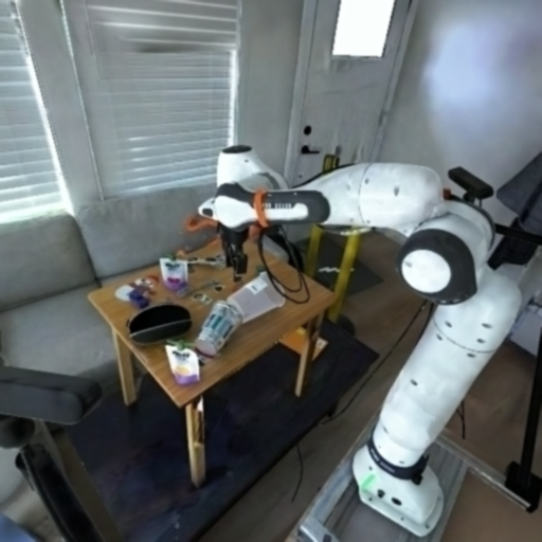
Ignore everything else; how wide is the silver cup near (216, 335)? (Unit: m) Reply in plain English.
The silver cup near (216, 335) is approximately 0.075 meters in width.
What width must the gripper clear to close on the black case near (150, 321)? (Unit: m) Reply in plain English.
In reality, the black case near (150, 321) is 0.099 meters wide.
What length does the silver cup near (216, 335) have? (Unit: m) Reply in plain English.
A ruler laid along the silver cup near (216, 335) would read about 0.144 meters.
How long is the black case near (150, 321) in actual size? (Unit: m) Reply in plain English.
The estimated length of the black case near (150, 321) is 0.165 meters.
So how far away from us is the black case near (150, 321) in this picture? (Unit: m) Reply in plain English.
The camera is separated from the black case near (150, 321) by 0.985 meters.
